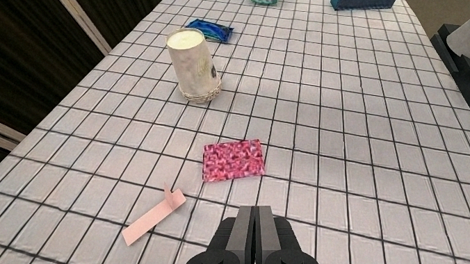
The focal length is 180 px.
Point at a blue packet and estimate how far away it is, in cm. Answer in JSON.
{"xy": [224, 36], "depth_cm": 41.1}
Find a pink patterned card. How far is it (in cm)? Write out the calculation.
Position in the image: (243, 163)
Edge pixels: (203, 164), (262, 156)
Span in the image = sqrt((262 - 203)^2 + (164 - 156)^2) = 60 px
True span: about 8.5 cm
Depth = focal length * true span / span in the image = 180 * 8.5 / 60 = 25.5 cm
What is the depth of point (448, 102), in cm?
32.5
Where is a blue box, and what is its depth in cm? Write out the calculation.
Position in the image: (346, 5)
Edge pixels: (330, 1), (391, 7)
Span in the image = sqrt((391 - 330)^2 + (7 - 1)^2) = 61 px
True span: about 16.7 cm
Depth = focal length * true span / span in the image = 180 * 16.7 / 61 = 49.3 cm
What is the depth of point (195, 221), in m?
0.220
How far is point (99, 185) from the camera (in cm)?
24.2
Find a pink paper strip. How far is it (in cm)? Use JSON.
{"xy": [159, 212], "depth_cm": 22.1}
